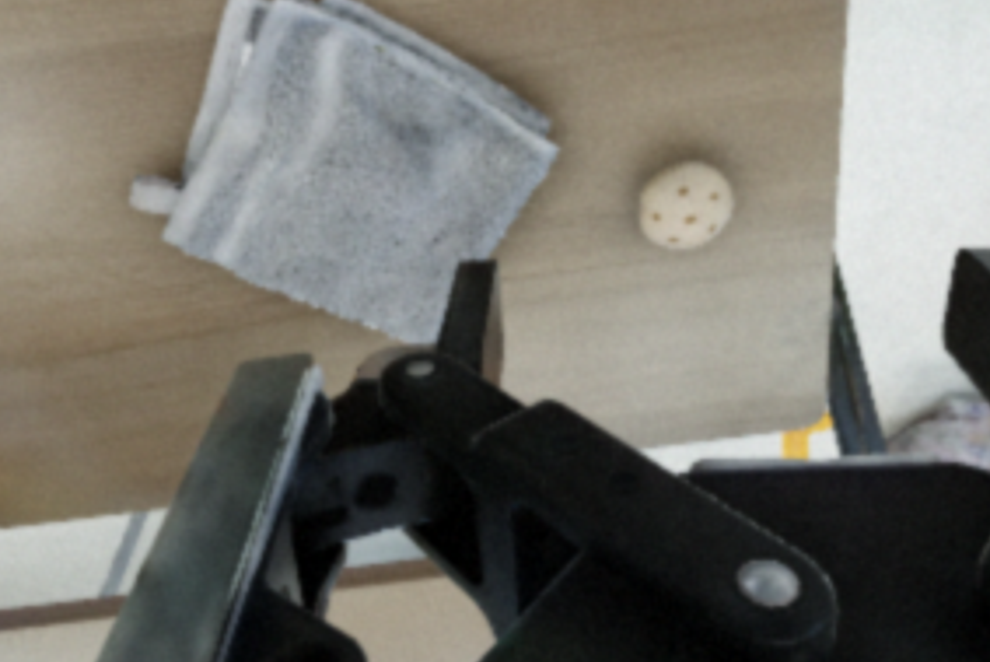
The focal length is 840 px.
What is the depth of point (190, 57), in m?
0.445
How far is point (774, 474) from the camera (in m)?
0.097
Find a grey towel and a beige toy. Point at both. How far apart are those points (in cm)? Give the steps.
Grey towel: pixel (421, 155), depth: about 46.3 cm
Beige toy: pixel (669, 208), depth: about 47.1 cm
Gap in the image plane: about 14.2 cm
Depth gap = 47.1 - 46.3 = 0.8 cm
Total distance = sqrt(gap in the image plane^2 + depth gap^2) = sqrt(14.2^2 + 0.8^2) = 14.2 cm
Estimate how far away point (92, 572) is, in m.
1.720
